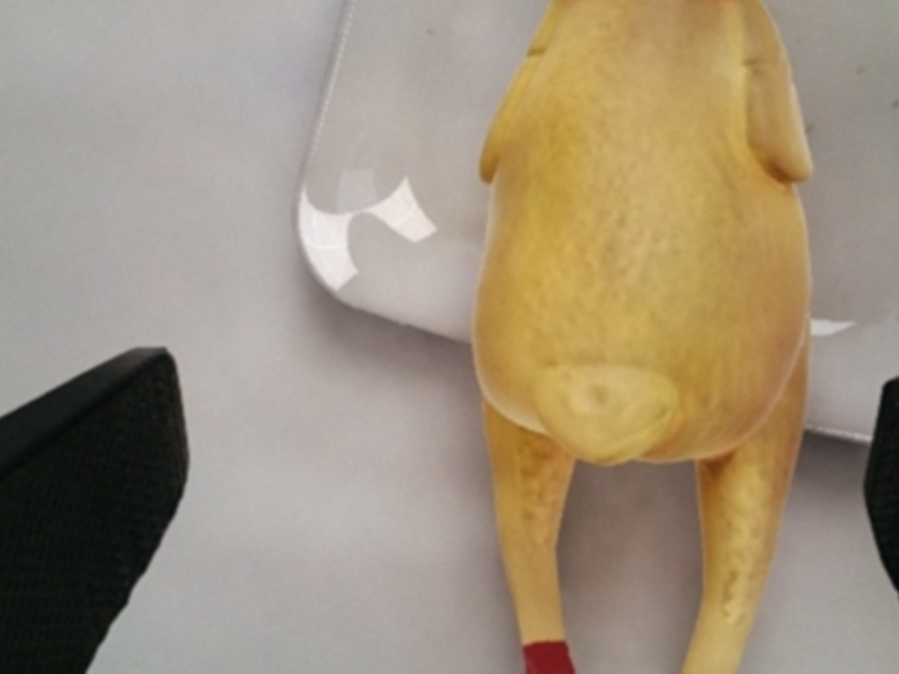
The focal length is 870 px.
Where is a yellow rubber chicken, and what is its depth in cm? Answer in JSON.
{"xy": [685, 247], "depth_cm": 18.9}
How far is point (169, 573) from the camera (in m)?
0.321
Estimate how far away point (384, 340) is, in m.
0.306
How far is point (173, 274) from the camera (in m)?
0.331
